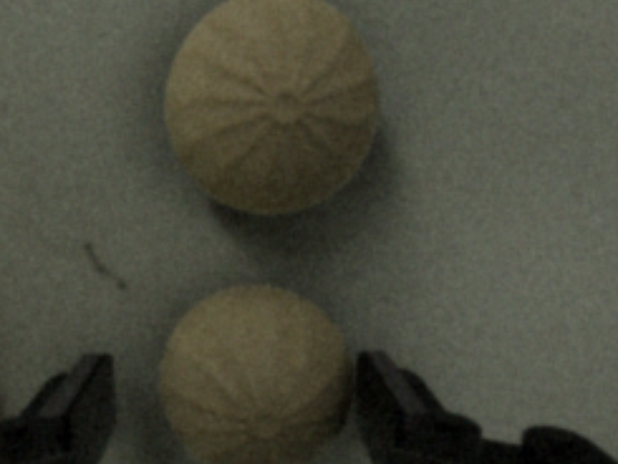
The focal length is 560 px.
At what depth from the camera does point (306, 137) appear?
11.9 centimetres

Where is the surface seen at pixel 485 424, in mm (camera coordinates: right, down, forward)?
(53, 60, 177)

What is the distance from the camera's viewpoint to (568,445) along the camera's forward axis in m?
0.102

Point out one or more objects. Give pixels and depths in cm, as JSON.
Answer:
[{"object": "white bun", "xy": [291, 364], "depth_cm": 12.9}]

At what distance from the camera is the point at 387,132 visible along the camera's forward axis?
15.9cm

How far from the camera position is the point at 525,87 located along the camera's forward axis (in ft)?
0.529

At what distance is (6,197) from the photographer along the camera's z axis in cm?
14.8

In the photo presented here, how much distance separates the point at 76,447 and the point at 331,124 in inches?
3.39

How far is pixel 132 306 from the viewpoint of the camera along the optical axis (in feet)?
0.517

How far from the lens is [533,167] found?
0.165 metres

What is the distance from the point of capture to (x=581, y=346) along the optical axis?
17.7 centimetres

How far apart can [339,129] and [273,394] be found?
0.199 feet

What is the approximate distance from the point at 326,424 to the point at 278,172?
61 mm

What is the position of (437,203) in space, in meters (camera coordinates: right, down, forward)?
(0.035, -0.007, 0.164)

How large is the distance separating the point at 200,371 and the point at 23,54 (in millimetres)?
95
